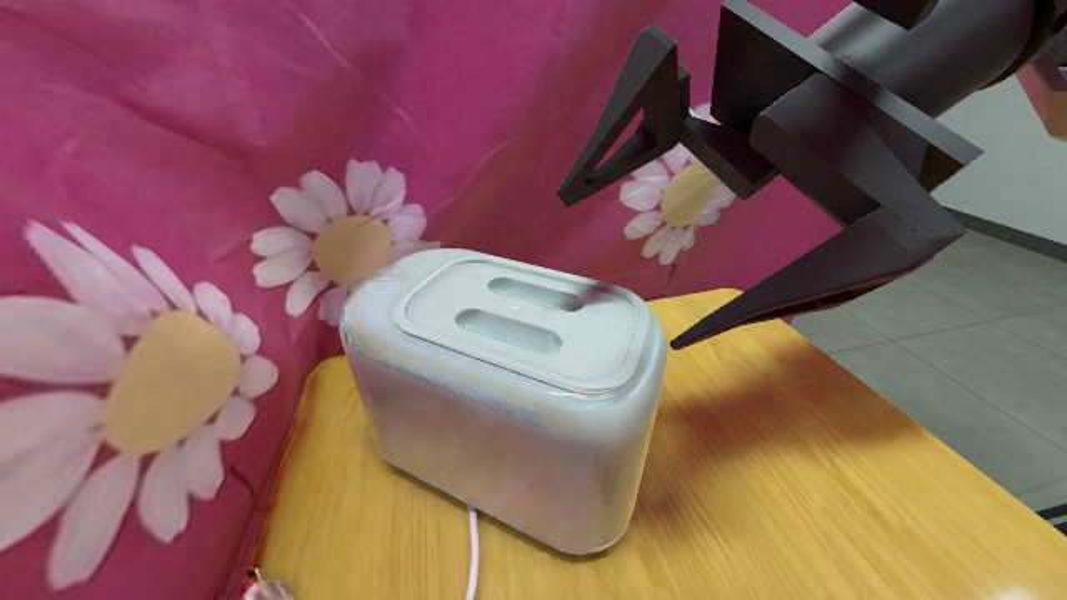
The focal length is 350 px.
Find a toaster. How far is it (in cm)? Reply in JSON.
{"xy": [462, 449], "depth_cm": 22.5}
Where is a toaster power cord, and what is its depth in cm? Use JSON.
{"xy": [470, 589], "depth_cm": 23.7}
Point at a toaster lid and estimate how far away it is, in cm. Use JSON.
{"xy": [556, 325], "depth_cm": 21.7}
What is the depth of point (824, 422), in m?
0.35
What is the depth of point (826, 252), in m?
0.11
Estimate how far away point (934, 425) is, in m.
1.21
